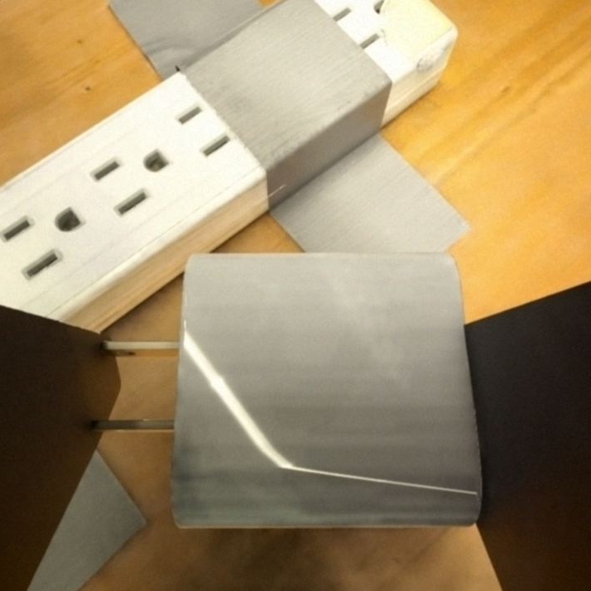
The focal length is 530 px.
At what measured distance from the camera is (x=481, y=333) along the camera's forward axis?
0.232ft

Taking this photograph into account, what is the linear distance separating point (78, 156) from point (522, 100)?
0.490 ft

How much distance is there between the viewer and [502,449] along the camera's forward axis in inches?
2.59

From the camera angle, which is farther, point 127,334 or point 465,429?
point 127,334

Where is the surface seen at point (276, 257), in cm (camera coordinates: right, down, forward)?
(-0.3, -0.6, 8.3)

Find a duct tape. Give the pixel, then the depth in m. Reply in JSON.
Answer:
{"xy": [252, 69], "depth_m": 0.154}

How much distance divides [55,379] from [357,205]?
4.78 inches

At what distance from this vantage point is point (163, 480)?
0.151 metres

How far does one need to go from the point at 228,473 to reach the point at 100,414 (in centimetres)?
2.9

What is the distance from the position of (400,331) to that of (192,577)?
10.6 cm

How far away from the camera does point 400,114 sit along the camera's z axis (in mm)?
186

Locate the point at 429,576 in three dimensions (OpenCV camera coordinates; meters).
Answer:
(0.036, 0.076, 0.145)

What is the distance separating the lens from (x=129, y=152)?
0.148 m

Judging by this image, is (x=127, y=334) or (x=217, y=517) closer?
(x=217, y=517)

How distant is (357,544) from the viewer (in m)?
0.147

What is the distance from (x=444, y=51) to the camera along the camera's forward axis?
16.5 centimetres

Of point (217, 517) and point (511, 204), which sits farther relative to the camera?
point (511, 204)

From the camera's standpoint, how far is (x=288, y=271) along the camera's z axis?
0.264 feet
